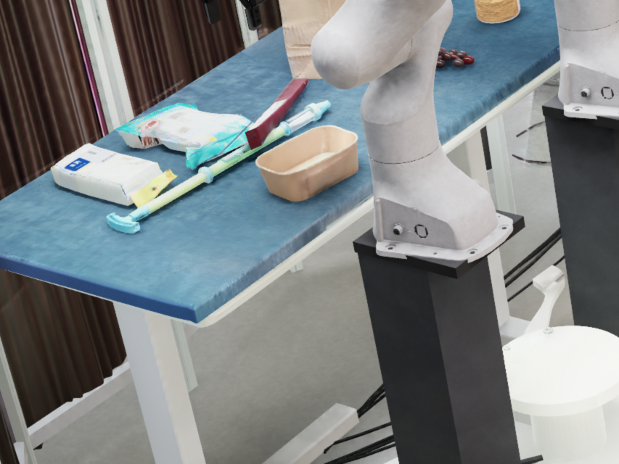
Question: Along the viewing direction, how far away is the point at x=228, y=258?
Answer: The camera is separated from the point at x=228, y=258 by 3.18m.

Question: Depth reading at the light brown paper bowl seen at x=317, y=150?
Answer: The light brown paper bowl seen at x=317, y=150 lies at roughly 3.43m from the camera.

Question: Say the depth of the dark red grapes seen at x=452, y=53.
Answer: The dark red grapes seen at x=452, y=53 lie at roughly 3.69m from the camera.

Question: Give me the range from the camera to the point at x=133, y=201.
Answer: The distance between the lens and the point at x=133, y=201 is 3.39m.

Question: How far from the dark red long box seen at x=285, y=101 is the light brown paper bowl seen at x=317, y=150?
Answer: The vector from the light brown paper bowl seen at x=317, y=150 to the dark red long box seen at x=285, y=101 has a length of 0.20m.

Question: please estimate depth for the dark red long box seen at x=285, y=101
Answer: The camera depth at the dark red long box seen at x=285, y=101 is 3.60m.

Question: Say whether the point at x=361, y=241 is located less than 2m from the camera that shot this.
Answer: No.

